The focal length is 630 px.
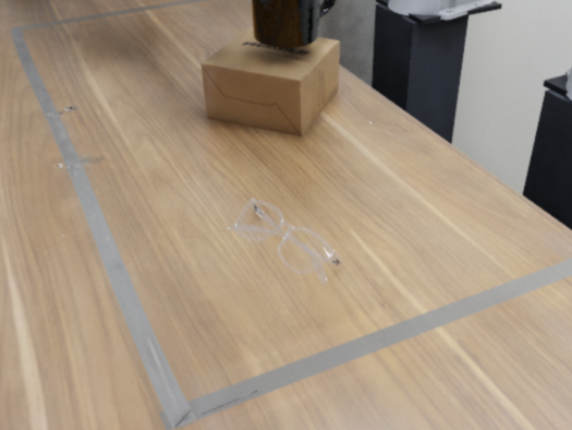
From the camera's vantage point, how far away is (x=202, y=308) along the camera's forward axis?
609 mm

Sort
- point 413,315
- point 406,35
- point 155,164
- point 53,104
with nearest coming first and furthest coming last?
1. point 413,315
2. point 155,164
3. point 53,104
4. point 406,35

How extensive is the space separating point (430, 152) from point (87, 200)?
1.445ft

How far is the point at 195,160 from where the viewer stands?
0.834 m

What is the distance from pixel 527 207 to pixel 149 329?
0.443m

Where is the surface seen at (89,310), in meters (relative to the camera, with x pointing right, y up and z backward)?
(-0.188, -0.091, -0.612)

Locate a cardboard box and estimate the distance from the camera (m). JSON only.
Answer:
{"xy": [275, 82], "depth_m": 0.844}

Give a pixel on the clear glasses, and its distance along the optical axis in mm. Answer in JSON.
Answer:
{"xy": [301, 243], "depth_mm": 638}

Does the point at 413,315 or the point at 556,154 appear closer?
the point at 413,315

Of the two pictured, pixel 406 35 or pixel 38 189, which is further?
pixel 406 35

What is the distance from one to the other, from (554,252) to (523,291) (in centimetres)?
7.7

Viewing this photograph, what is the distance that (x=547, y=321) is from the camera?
57.7 cm

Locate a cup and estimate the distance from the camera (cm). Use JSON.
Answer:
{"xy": [294, 11], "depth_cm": 81.1}

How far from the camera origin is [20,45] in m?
1.199

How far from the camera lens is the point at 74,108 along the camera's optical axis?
0.973 m

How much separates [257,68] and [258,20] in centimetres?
6.2

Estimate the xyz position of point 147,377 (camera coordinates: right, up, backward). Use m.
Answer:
(-0.118, -0.138, -0.543)

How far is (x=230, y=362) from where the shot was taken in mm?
552

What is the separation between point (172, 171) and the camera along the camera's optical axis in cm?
81.4

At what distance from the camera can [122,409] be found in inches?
20.36
